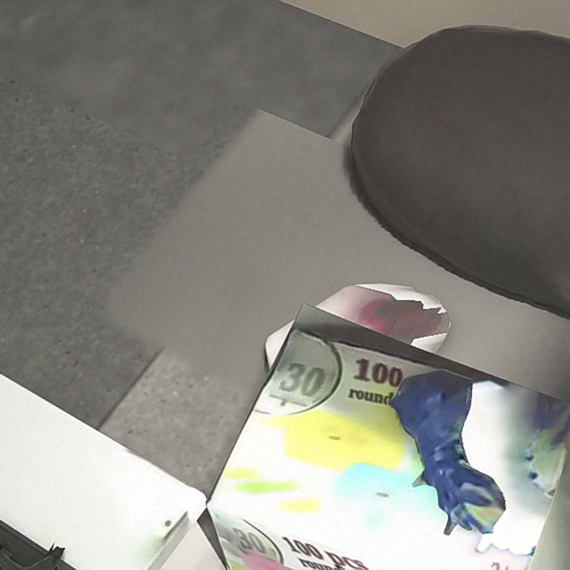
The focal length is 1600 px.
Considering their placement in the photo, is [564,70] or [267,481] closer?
[267,481]

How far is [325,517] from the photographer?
1.213m

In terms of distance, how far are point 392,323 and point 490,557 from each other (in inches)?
15.56

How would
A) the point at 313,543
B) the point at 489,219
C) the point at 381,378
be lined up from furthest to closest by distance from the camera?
the point at 489,219, the point at 381,378, the point at 313,543

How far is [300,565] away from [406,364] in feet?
0.599

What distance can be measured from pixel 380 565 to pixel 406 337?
15.66 inches

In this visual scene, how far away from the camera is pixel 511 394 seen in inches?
49.47

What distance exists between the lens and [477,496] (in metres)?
1.189

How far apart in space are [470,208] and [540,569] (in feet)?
1.401

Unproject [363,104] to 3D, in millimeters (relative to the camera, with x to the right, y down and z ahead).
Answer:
(80, -182, 1615)

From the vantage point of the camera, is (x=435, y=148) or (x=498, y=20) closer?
(x=435, y=148)

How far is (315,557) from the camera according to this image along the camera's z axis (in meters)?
1.222

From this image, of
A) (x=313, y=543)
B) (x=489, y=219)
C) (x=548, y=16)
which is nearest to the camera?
(x=313, y=543)

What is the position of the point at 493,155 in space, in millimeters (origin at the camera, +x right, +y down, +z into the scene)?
(195, -121, 1491)

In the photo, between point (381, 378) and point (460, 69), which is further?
point (460, 69)

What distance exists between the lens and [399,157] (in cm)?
155.0

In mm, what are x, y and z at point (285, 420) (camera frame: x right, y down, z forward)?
(0, 108, 1266)

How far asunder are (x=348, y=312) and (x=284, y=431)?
29.9cm

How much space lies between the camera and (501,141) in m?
1.494

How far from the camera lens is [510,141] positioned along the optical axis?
4.896 ft

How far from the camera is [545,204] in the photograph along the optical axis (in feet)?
4.810

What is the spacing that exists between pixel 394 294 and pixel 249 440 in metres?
0.345

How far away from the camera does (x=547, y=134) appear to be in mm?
1483
